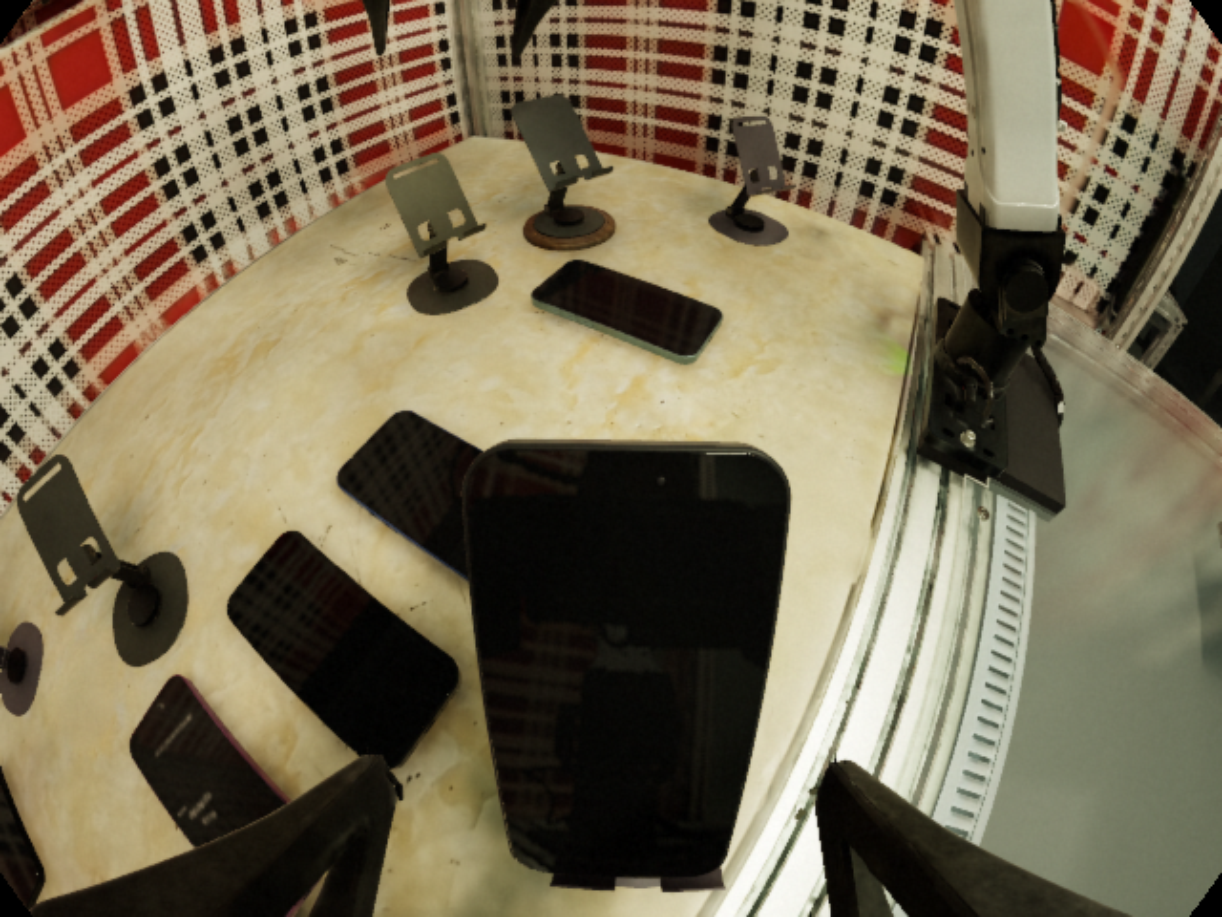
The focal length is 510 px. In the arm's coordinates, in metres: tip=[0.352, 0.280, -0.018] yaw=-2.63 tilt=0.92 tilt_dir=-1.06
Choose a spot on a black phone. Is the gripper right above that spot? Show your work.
Black phone: at (598, 717)
Going straight down, the gripper lands at: (607, 797)
Offset right in the picture ≈ -0.003 m
Offset up in the picture ≈ 0.021 m
Picture right, in the arm's axes = (cos(yaw), sin(yaw)) = (cos(-2.63), sin(-2.63)) = (-0.872, -0.490)
Picture up, in the arm's axes = (-sin(yaw), cos(yaw)) = (0.490, -0.872)
Move = offset right × picture right + offset up × picture up = -0.003 × (-0.872, -0.490) + 0.021 × (0.490, -0.872) = (0.013, -0.017) m
New position = tip + move = (0.352, 0.280) + (0.013, -0.017) = (0.365, 0.263) m
Length of the move = √(0.013² + (-0.017)²) = 0.021 m
Lined up (within 0.02 m)? 0.021 ≥ 0.02, so no
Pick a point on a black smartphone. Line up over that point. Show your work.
Black smartphone: at (289, 616)
Going straight down, the gripper lands at: (607, 797)
Offset right in the picture ≈ -0.179 m
Offset up in the picture ≈ 0.069 m
Picture right, in the arm's axes = (cos(yaw), sin(yaw)) = (cos(-2.63), sin(-2.63)) = (-0.872, -0.490)
Picture up, in the arm's axes = (-sin(yaw), cos(yaw)) = (0.490, -0.872)
Move = offset right × picture right + offset up × picture up = -0.179 × (-0.872, -0.490) + 0.069 × (0.490, -0.872) = (0.190, 0.028) m
New position = tip + move = (0.352, 0.280) + (0.190, 0.028) = (0.542, 0.308) m
Length of the move = √(0.190² + 0.028²) = 0.192 m
Lined up to begin with (within 0.02 m)? 0.192 ≥ 0.02, so no
